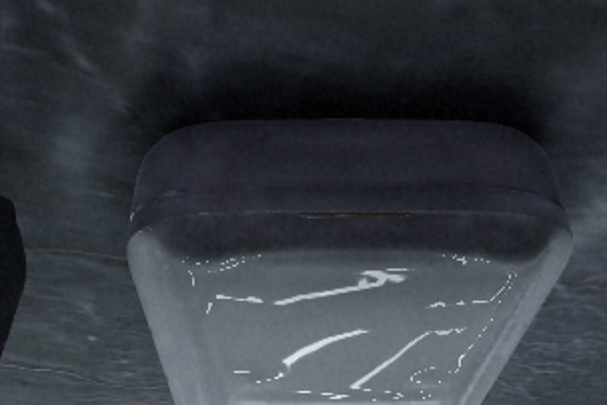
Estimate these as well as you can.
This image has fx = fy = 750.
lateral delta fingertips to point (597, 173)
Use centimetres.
3.2 right
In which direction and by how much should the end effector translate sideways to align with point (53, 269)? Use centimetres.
4.2 left
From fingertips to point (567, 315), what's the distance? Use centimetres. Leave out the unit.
6.6
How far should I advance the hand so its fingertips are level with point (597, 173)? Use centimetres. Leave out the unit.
0.9
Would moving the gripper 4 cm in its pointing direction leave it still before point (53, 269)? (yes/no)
no
